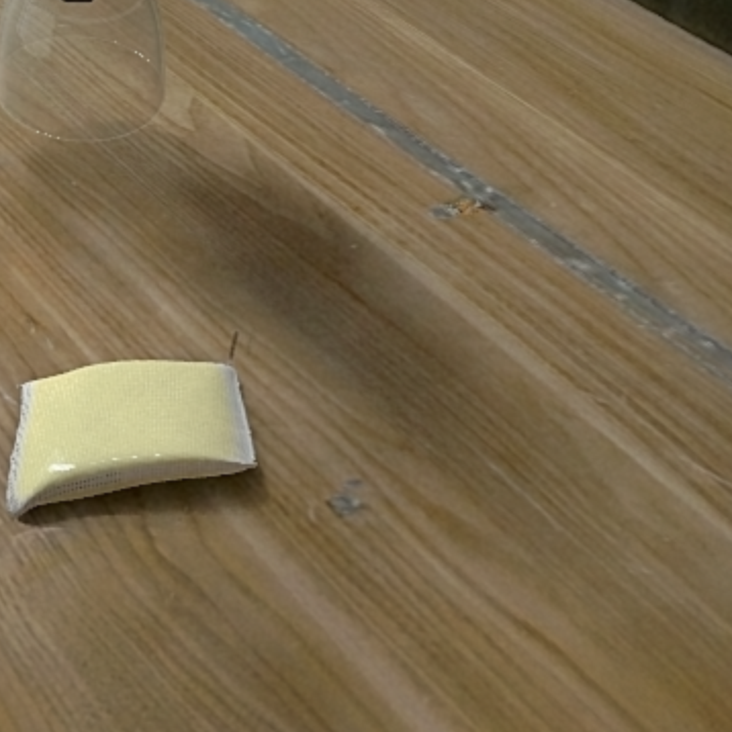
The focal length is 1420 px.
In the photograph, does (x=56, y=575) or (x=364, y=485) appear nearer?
(x=56, y=575)

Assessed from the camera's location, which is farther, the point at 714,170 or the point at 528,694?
the point at 714,170

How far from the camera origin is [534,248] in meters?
0.763

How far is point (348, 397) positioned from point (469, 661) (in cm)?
15.5

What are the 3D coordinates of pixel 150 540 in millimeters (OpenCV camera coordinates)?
(-88, 71, 576)

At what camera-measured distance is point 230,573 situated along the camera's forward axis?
567 mm

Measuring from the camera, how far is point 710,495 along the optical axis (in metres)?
0.628

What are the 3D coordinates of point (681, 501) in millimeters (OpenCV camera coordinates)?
(137, 59, 623)

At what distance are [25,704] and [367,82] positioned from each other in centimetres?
49.8

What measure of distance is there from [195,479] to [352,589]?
0.088 meters

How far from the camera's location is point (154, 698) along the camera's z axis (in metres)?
0.518

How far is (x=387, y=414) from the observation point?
64.9 centimetres

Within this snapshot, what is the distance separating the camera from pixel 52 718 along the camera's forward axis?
506mm

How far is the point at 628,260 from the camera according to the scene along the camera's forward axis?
2.500 ft

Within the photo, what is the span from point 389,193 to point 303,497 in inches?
9.68

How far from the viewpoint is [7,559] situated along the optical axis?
561 mm

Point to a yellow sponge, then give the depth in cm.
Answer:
(170, 426), 59.8 cm

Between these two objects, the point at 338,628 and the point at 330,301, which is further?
the point at 330,301
